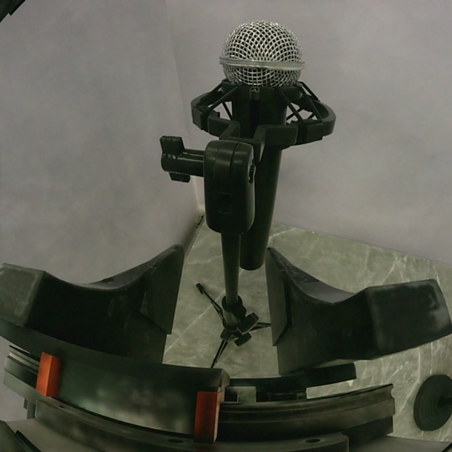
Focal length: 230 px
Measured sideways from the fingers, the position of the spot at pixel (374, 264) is 28.9 centimeters right.
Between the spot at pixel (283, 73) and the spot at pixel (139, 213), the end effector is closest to the spot at pixel (283, 73).
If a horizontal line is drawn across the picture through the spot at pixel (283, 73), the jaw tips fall below it.
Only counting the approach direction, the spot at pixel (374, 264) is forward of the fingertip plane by 11.4 centimeters.
